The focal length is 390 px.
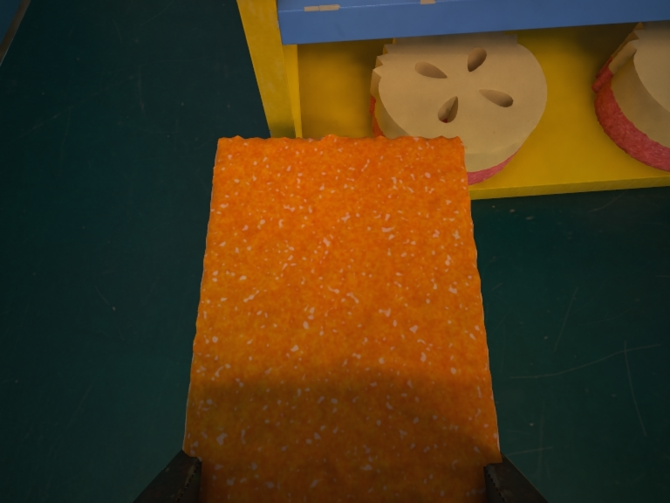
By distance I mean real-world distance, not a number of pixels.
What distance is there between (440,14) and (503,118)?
11.0 cm

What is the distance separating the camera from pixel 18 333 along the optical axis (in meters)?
0.228

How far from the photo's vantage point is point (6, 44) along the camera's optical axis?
1.279 feet

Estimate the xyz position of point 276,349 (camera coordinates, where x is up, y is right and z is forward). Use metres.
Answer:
(-0.023, -0.013, 0.088)

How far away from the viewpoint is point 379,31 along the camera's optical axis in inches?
4.99

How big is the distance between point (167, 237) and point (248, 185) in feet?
0.554

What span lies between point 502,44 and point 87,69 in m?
0.295

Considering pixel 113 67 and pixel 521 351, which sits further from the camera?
pixel 113 67

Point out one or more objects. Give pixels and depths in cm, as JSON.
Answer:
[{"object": "orange cleaning sponge", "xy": [290, 318], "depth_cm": 9.1}]

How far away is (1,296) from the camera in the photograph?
0.235 metres

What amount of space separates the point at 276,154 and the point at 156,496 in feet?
0.265

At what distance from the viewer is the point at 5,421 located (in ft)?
0.697

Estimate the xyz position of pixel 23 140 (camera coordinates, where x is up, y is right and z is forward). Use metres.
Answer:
(0.078, -0.220, 0.272)

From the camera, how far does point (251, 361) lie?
0.087 meters

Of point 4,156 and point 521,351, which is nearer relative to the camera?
point 521,351

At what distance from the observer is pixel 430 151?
0.104m

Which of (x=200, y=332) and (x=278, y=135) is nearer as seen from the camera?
(x=200, y=332)

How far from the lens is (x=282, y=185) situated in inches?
4.01
